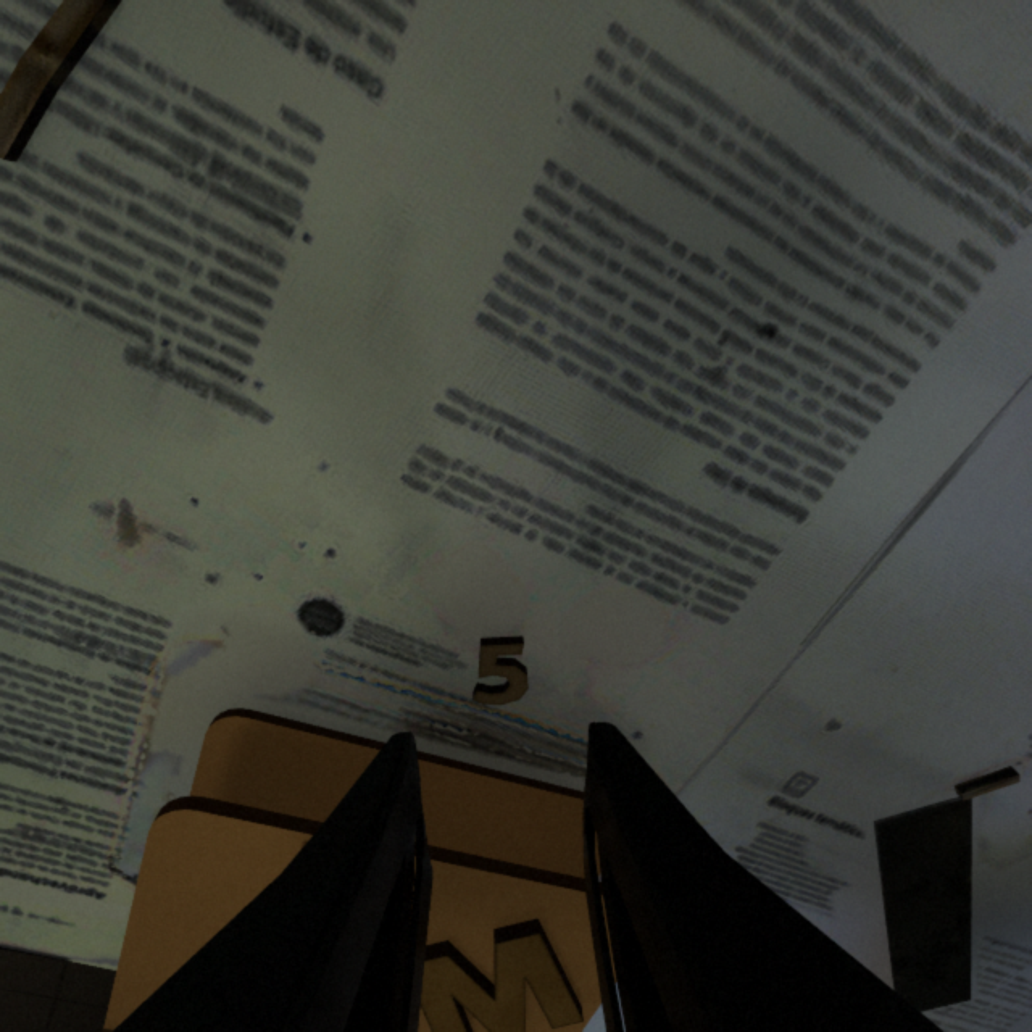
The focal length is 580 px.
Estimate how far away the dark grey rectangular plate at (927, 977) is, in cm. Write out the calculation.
Real size ≈ 2.6 cm
Edges: (883, 904), (972, 904)
Size in the image = 972 - 883 = 89 px
Depth = focal length × real size / size in the image = 580 × 2.6 / 89 = 16.9 cm
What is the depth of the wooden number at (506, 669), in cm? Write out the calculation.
Real size ≈ 1.0 cm
Edges: (479, 669), (527, 669)
Size in the image = 527 - 479 = 48 px
Depth = focal length × real size / size in the image = 580 × 1.0 / 48 = 12.1 cm
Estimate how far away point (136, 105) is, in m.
0.080
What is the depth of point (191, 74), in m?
0.079
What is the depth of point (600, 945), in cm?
7.7
